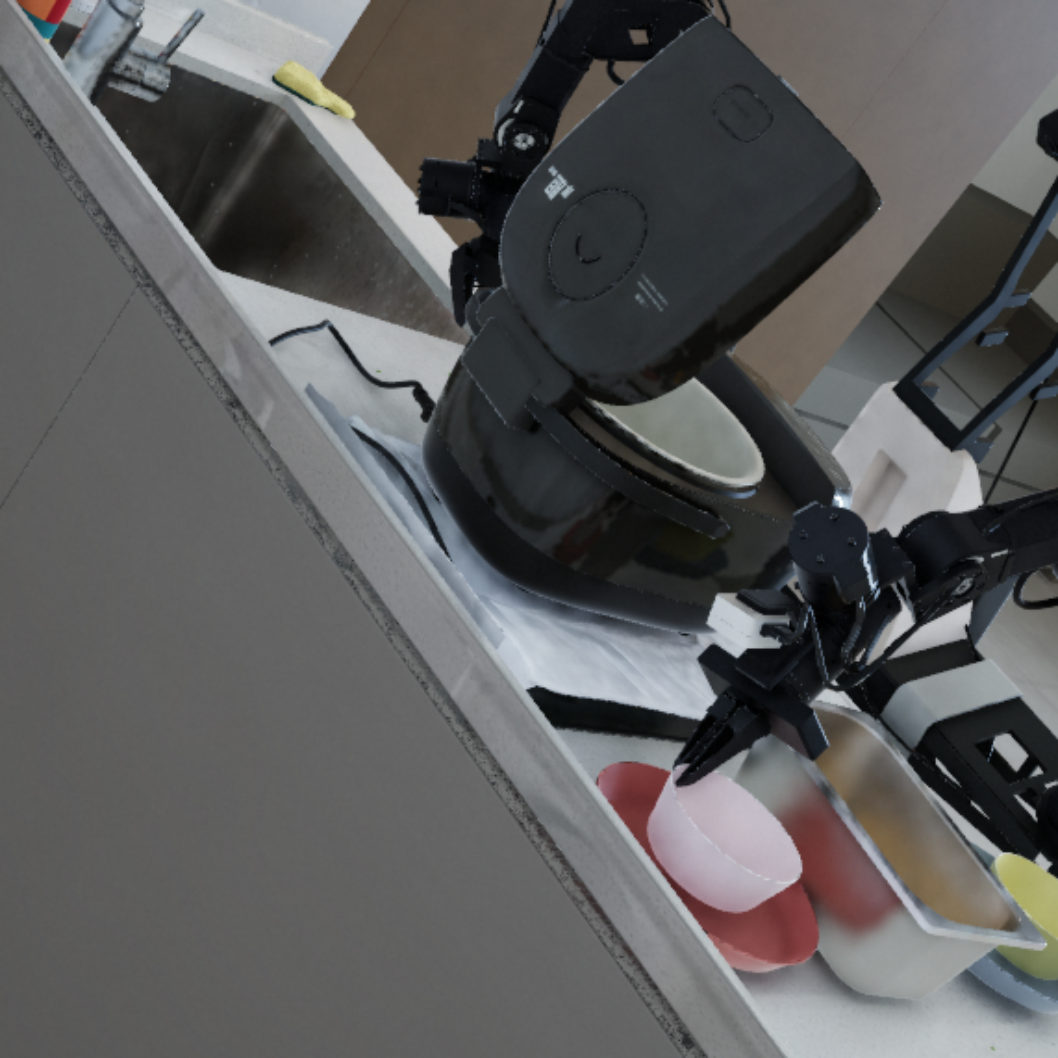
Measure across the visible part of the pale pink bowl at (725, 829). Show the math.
Actual span ≈ 10.7 cm
Edge pixels: (664, 787), (772, 895)
Span in the image = √((772 − 664)² + (895 − 787)²) = 153 px
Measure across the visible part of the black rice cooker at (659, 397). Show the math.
Actual span ≈ 44.8 cm
Edge pixels: (591, 611), (767, 66)
Span in the image = √((767 − 591)² + (611 − 66)²) = 573 px
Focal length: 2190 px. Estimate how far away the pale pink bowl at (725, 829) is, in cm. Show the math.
Distance from the camera = focal length × actual span / span in the image = 2190 × 10.7 / 153 = 153.2 cm
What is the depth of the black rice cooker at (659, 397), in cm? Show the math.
Distance from the camera = focal length × actual span / span in the image = 2190 × 44.8 / 573 = 171.2 cm
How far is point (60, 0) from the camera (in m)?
2.075
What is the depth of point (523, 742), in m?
1.556
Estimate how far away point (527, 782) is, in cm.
155.1
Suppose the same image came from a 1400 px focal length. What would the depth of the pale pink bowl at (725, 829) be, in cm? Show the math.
Distance from the camera = focal length × actual span / span in the image = 1400 × 10.7 / 153 = 97.9 cm
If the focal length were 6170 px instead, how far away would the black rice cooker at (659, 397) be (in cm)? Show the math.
Distance from the camera = focal length × actual span / span in the image = 6170 × 44.8 / 573 = 482.4 cm
